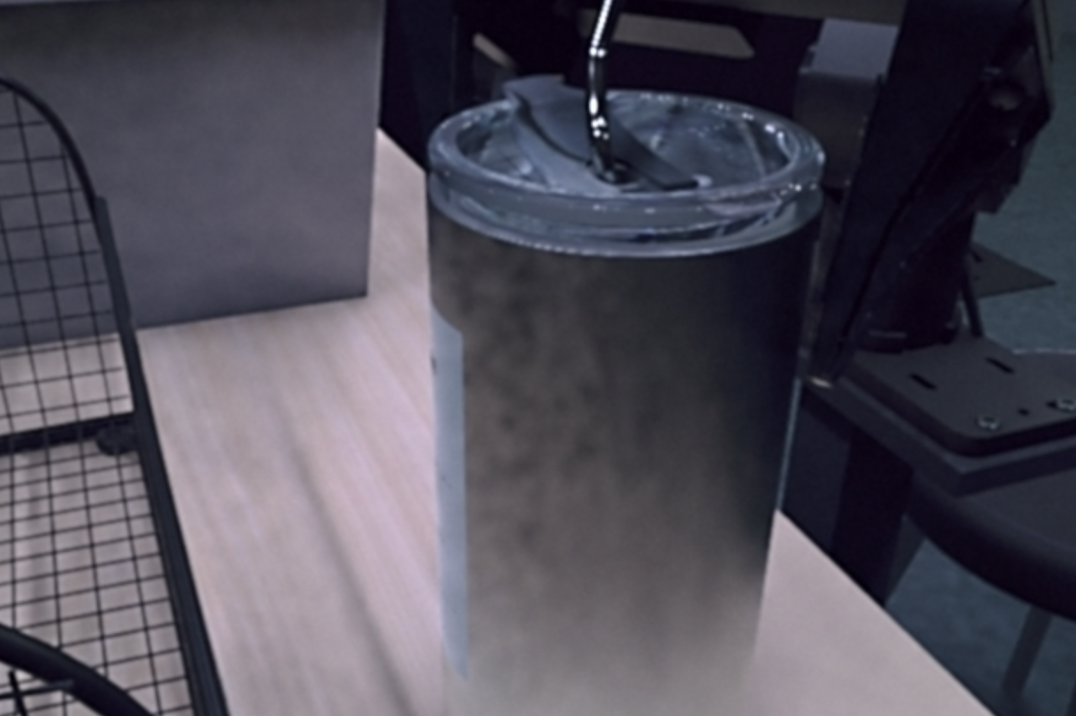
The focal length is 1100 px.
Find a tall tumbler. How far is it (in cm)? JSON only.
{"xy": [625, 452], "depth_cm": 23.0}
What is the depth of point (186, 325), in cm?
55.5
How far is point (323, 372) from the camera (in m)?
0.511
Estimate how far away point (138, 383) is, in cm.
28.5
